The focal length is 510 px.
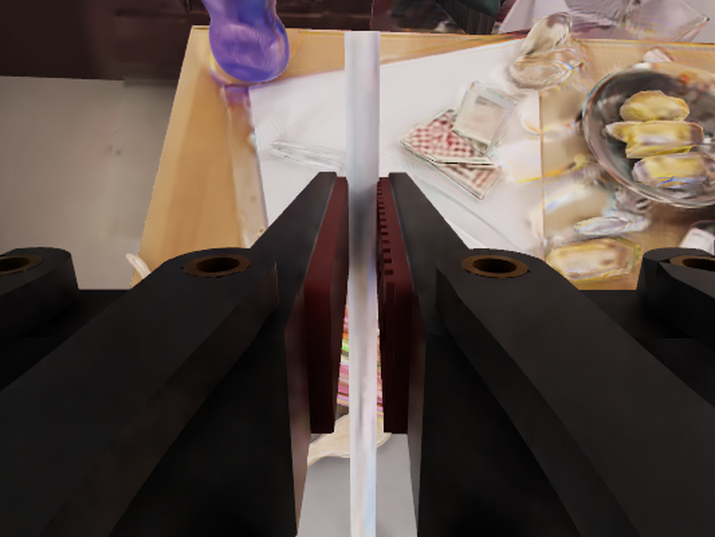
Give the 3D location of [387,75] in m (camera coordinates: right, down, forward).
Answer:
(0.027, -0.178, 0.468)

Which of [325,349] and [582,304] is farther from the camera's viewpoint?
[325,349]

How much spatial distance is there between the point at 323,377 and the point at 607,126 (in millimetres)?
439

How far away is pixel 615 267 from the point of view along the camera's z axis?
373 millimetres

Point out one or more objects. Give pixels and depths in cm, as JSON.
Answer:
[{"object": "checkered flat square", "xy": [442, 136], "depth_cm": 43.1}, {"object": "wrapped sweet", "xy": [649, 102], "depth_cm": 43.1}, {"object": "white glue stick", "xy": [361, 428], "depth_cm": 13.8}, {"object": "purple container", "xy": [236, 50], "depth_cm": 43.4}]

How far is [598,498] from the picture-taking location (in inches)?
0.86

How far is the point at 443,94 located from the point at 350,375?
38.1 centimetres

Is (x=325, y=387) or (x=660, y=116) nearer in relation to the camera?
(x=325, y=387)

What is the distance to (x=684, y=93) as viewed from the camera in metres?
0.45

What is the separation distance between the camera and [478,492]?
1.92 inches

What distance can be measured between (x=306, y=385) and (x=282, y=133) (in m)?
0.41

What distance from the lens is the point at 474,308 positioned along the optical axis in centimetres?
3.8

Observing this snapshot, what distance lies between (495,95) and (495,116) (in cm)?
2.7

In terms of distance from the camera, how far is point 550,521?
0.164ft

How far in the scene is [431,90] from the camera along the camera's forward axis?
460 mm

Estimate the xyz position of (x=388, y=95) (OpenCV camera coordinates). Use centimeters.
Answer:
(2.8, -15.6, 45.8)

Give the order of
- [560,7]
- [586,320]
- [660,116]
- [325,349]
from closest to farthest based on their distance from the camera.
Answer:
[586,320] → [325,349] → [660,116] → [560,7]

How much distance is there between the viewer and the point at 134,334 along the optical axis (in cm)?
3.4
